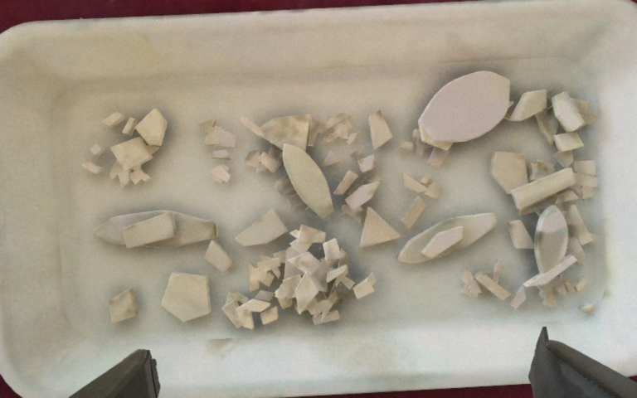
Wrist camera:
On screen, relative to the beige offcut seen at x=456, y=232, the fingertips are lower.
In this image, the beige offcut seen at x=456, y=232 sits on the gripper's right.
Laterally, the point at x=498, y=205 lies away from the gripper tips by 2.9 inches right.
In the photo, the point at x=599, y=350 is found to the right of the gripper.
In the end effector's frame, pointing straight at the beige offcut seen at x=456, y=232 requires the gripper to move down.
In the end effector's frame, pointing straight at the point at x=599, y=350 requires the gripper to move down.
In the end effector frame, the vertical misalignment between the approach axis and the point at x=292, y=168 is 0.4 inches up.
